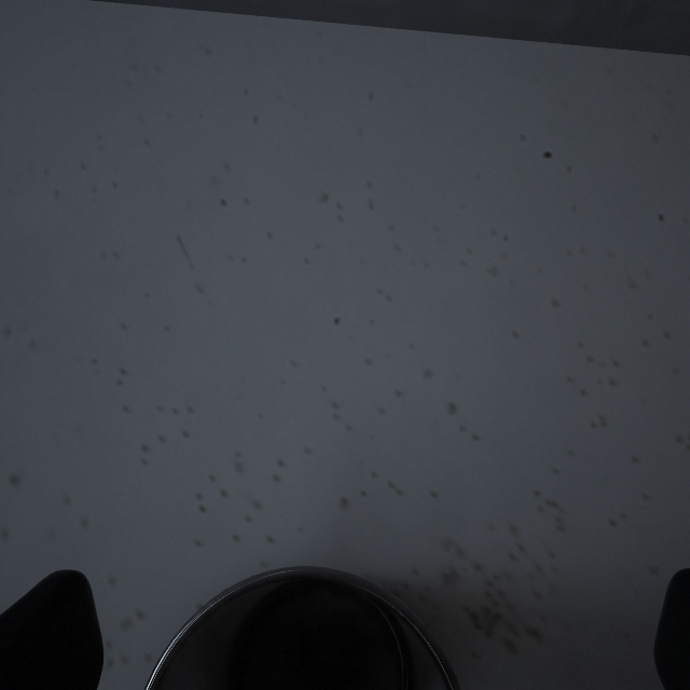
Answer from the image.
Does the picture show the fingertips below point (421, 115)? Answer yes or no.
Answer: Yes.
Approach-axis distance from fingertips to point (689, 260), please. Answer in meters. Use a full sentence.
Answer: The gripper's remaining advance to be level with point (689, 260) is 0.171 m.
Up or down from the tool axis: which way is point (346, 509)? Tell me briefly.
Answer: It's down in the gripper's frame.
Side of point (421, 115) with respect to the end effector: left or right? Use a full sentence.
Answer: With the gripper as reference, point (421, 115) sits to the right.
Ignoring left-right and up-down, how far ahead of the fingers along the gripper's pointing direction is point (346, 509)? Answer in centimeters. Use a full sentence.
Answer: Ignoring sideways offset, point (346, 509) is ahead of the fingertips along the approach axis by 10.2 cm.
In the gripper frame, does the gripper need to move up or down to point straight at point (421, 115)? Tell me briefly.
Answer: Move the gripper up.
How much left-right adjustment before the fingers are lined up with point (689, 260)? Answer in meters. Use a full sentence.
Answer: To be in line with point (689, 260), the fingertips should slide 0.147 m right.
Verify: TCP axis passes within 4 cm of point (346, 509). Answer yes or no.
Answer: no
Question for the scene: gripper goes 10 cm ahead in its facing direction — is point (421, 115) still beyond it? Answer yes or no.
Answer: yes
